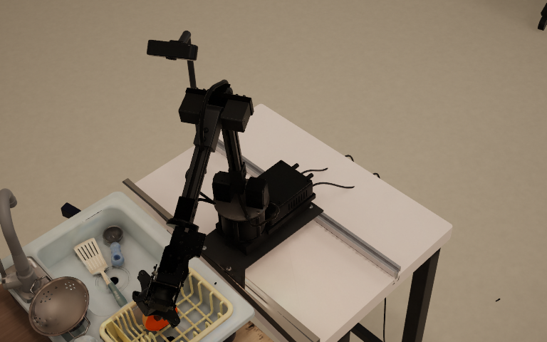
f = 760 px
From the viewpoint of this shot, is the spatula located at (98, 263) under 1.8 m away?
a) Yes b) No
a
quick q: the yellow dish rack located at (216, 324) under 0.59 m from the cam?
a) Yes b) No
b
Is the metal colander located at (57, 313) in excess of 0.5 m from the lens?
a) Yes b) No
a
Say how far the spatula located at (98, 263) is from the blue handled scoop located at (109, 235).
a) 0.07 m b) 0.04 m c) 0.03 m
a
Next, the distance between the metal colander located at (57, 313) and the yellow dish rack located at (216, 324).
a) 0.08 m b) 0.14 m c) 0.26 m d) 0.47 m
c
